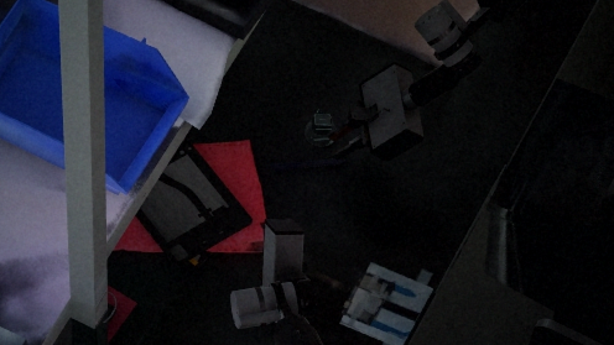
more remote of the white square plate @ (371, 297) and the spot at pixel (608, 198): the white square plate @ (371, 297)
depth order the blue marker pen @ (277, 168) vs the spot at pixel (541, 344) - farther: the blue marker pen @ (277, 168)
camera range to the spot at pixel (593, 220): 15.3 feet
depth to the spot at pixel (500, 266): 15.7 feet
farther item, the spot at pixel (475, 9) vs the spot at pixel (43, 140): the spot at pixel (475, 9)
